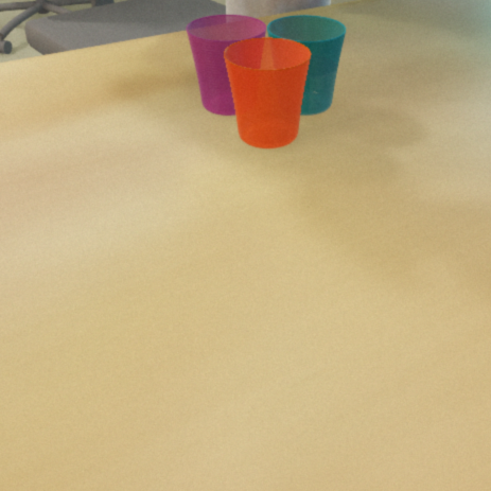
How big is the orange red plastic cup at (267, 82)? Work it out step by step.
Physical size ≈ 10.2 cm
Edges: (267, 37), (267, 148)
Size in pixels = 148 − 37 = 111 px
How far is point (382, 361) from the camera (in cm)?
36.7
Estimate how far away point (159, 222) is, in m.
0.475
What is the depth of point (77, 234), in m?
0.460
